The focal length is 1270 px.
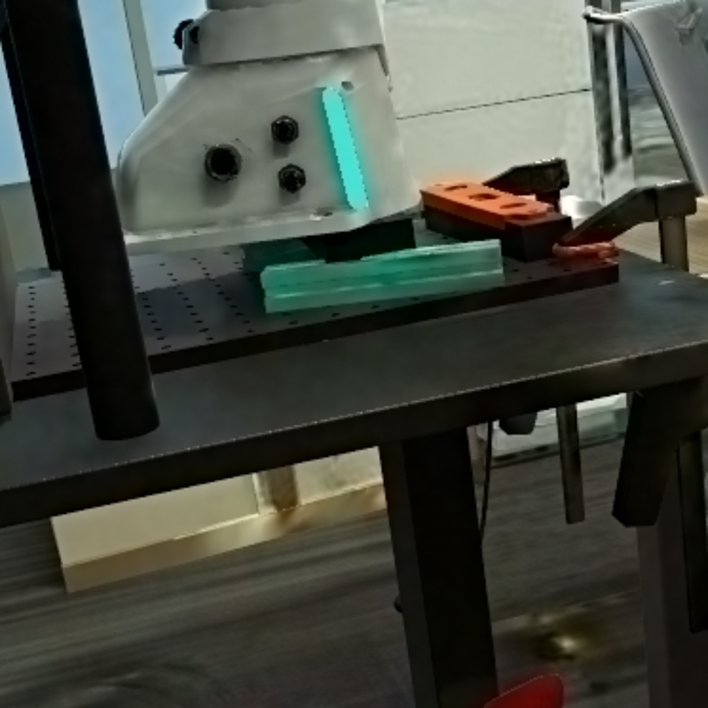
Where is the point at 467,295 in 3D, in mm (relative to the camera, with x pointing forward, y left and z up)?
(774, -70, 36)

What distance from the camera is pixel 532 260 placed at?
0.837m

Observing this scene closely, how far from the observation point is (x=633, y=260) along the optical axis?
33.52 inches

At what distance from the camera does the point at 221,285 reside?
2.965 ft

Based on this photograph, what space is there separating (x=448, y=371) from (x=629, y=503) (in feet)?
0.857

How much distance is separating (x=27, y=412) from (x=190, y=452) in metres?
0.142

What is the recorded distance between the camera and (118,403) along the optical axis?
2.041 feet

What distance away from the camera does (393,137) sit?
839 mm

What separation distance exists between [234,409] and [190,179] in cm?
20.6

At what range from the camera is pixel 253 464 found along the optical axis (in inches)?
23.93

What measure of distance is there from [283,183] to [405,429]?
23.8 cm

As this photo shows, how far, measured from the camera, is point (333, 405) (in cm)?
63.3

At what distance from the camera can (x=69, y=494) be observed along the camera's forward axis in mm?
591

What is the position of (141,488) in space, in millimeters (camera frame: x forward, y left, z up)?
(598, 99, -63)

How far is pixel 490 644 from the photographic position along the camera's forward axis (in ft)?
3.150

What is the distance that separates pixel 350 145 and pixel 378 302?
100mm

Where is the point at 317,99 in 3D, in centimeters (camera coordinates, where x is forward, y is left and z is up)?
(78.9, 2.2, 15.7)

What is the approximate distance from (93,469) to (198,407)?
3.38 inches
